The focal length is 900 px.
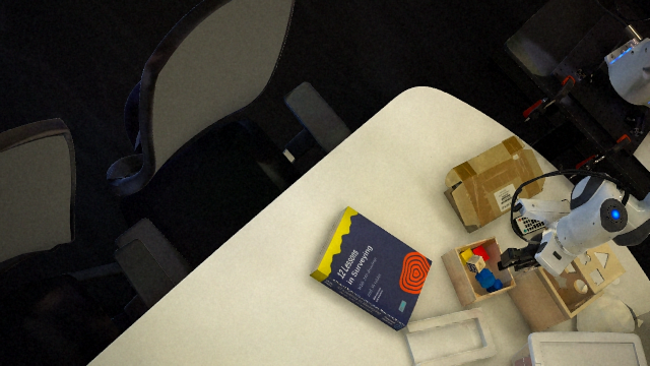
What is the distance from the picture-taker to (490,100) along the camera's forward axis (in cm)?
354.5

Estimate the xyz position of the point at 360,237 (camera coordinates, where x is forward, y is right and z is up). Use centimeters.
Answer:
(204.6, 7.9, -12.3)

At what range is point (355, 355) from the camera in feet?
6.479

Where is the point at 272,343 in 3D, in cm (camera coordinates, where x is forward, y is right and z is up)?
(190.0, -11.0, -33.7)

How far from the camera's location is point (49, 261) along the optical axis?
8.300 feet

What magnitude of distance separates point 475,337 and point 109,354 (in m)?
0.858

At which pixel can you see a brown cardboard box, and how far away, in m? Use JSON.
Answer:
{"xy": [497, 169], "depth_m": 2.284}

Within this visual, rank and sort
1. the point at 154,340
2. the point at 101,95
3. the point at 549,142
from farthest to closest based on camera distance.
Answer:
the point at 101,95 → the point at 549,142 → the point at 154,340

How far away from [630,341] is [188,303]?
107.4 centimetres

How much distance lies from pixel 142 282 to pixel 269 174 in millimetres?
600

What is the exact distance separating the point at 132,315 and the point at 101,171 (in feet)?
2.585

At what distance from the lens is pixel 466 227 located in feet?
7.362

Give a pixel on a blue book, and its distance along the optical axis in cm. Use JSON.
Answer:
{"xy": [347, 251], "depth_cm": 201.7}

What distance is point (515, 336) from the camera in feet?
7.170

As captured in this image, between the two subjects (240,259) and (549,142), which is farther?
(549,142)

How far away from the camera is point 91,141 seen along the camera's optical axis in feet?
8.966

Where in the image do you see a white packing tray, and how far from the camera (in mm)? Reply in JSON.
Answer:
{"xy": [427, 350], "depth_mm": 2045}

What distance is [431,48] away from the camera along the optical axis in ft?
11.541

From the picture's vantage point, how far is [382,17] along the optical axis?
346.9cm

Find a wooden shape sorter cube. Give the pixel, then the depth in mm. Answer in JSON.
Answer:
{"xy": [532, 289], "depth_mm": 2156}
